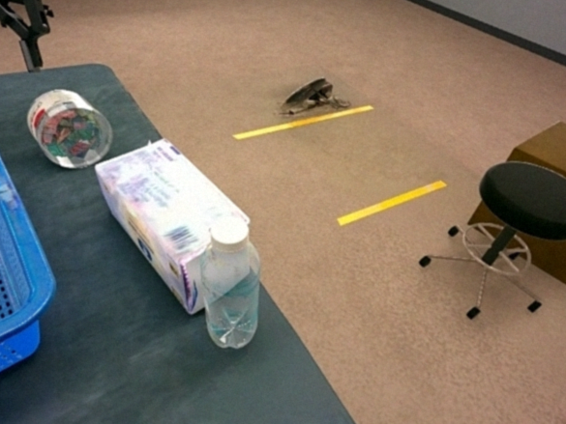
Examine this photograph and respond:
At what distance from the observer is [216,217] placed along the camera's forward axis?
1.313 feet

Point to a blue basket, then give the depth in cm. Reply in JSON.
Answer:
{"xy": [19, 330], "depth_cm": 28.8}

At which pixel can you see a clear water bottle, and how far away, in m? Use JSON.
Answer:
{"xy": [231, 304], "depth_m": 0.321}

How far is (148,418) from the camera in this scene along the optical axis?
13.24 inches

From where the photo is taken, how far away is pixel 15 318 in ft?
0.954

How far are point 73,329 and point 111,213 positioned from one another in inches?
6.93

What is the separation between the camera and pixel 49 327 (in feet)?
1.283

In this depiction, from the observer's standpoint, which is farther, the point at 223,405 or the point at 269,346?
the point at 269,346

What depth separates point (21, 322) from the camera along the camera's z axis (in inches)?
11.40

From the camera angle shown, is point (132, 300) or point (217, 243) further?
point (132, 300)

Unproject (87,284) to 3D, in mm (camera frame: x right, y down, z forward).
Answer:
(-229, 85, 433)

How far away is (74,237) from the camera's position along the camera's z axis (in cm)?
48.2

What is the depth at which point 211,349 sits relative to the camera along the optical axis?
388 mm

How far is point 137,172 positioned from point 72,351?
0.205m

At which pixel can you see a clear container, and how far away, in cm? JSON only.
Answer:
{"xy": [34, 112], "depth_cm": 53.7}

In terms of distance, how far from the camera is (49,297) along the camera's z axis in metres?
0.308

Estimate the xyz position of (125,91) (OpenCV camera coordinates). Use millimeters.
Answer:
(-327, -250, 770)

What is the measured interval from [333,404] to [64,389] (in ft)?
0.843

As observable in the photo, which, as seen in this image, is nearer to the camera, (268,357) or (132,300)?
(268,357)

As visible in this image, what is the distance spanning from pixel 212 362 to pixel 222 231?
6.57 inches
